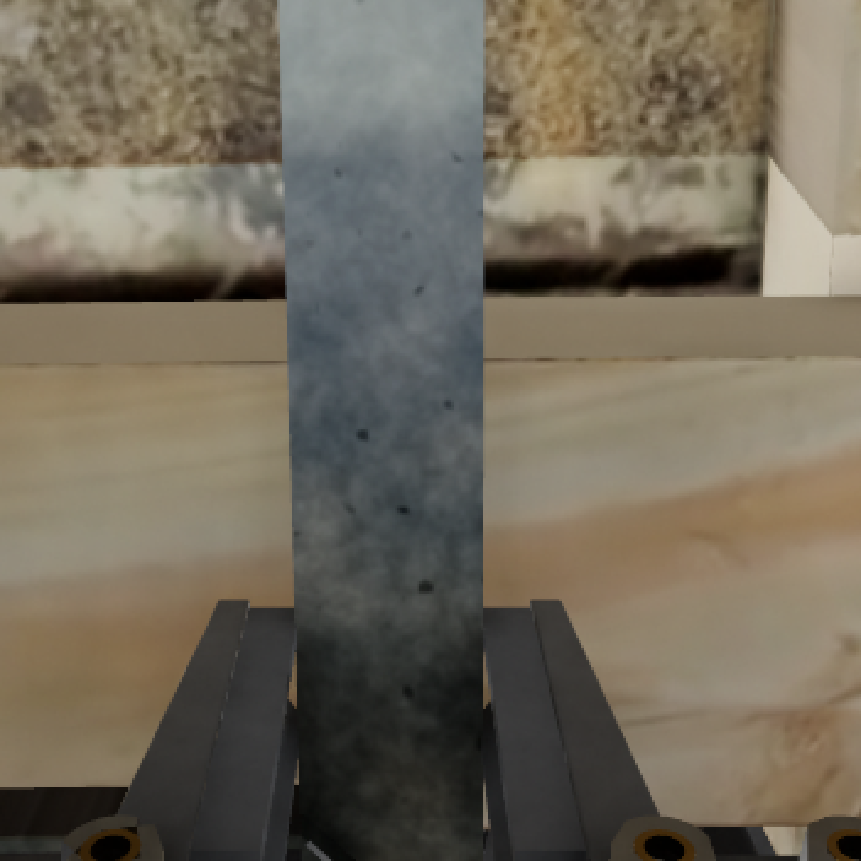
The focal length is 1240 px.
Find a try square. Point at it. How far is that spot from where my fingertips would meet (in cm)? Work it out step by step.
Where the fingertips would meet: pixel (389, 675), depth ~ 18.7 cm
Try square: pixel (401, 52), depth ~ 16.7 cm
Ahead = object depth - fingertip depth = 16.7 - 18.7 = -2.0 cm
Right of the fingertips ~ 0.2 cm
Down from the fingertips ~ -9.0 cm
Distance = sqrt(ahead**2 + right**2 + down**2) = sqrt((-2.0)**2 + 0.2**2 + (-9.0)**2) = 9.2 cm
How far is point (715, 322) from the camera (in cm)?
25.1
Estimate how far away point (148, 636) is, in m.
0.240
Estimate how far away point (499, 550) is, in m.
0.236
